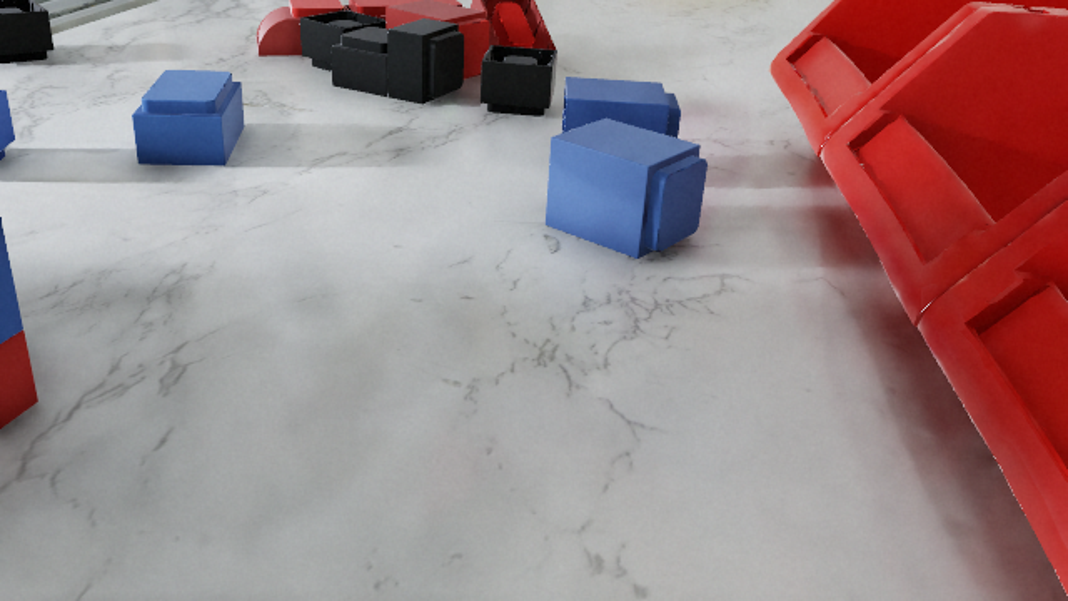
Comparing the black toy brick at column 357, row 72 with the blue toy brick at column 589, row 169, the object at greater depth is the black toy brick.
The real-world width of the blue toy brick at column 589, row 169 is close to 0.052 m.
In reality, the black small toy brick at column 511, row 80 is 0.033 m wide.
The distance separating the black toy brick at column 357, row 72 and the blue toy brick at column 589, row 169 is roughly 0.189 m.
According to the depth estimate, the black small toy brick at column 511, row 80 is 0.442 m from the camera.
